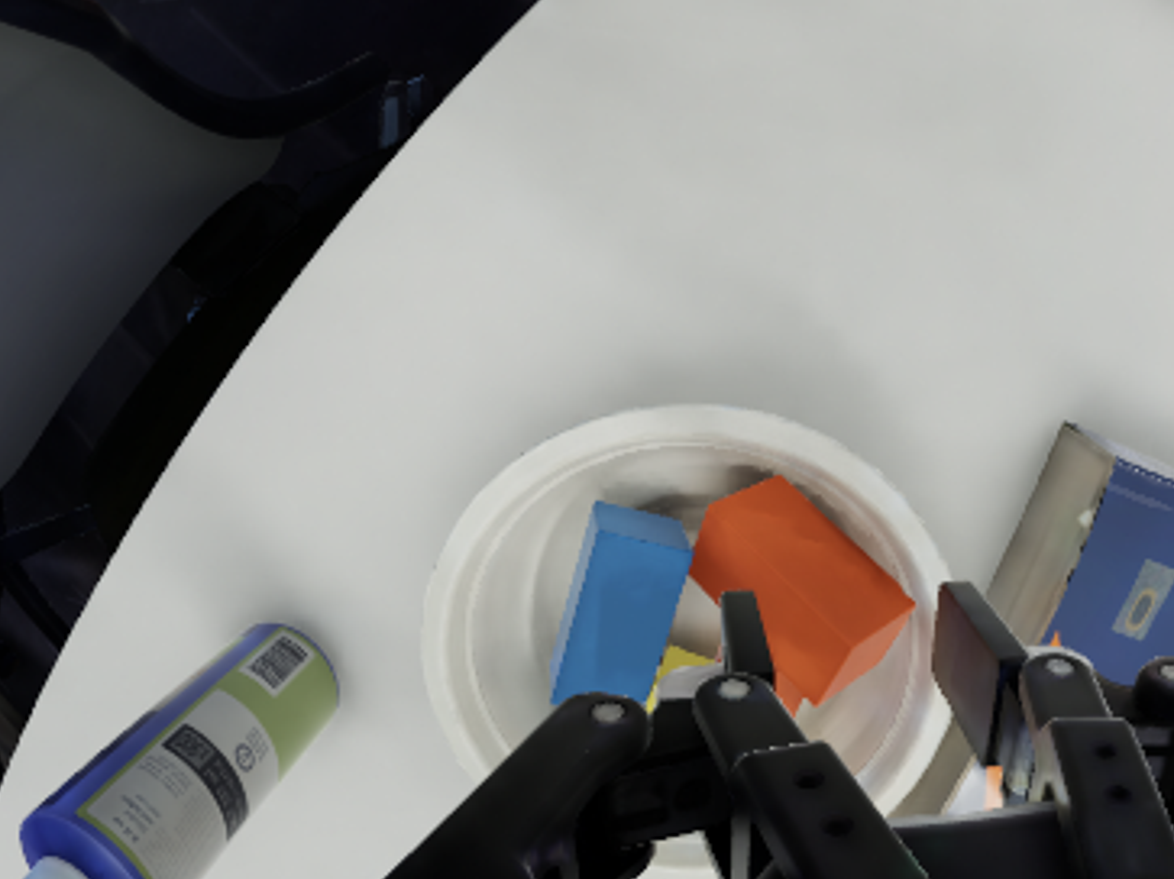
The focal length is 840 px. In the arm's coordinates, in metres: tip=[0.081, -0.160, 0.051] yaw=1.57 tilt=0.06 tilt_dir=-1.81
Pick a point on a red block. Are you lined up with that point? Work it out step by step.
Red block: pixel (787, 557)
Spot straight below the gripper: (809, 502)
Gap right in the image ~ -0.008 m
Gap up in the image ~ -0.009 m
Image right, in the arm's axes = (cos(yaw), sin(yaw)) = (cos(1.57), sin(1.57)) = (0.001, 1.000)
Image up, in the arm's axes = (-sin(yaw), cos(yaw)) = (-1.000, 0.001)
Move = gap right * image right + gap up * image up = -0.008 * (0.001, 1.000) + (-0.009) * (-1.000, 0.001) = (0.009, -0.008) m
Target = tip + move = (0.081, -0.160) + (0.009, -0.008) = (0.090, -0.168) m
Length of the move = sqrt(0.009**2 + (-0.008)**2) = 0.012 m
Lined up (within 0.02 m)? 0.012 < 0.02, so yes
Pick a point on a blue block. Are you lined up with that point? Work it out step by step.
Blue block: pixel (645, 576)
Spot straight below the gripper: (809, 502)
Gap right in the image ~ -0.049 m
Gap up in the image ~ -0.019 m
Image right, in the arm's axes = (cos(yaw), sin(yaw)) = (cos(1.57), sin(1.57)) = (0.001, 1.000)
Image up, in the arm's axes = (-sin(yaw), cos(yaw)) = (-1.000, 0.001)
Move = gap right * image right + gap up * image up = -0.049 * (0.001, 1.000) + (-0.019) * (-1.000, 0.001) = (0.019, -0.049) m
Target = tip + move = (0.081, -0.160) + (0.019, -0.049) = (0.100, -0.209) m
Length of the move = sqrt(0.019**2 + (-0.049)**2) = 0.053 m
Lined up (within 0.02 m)? 0.053 >= 0.02, so no
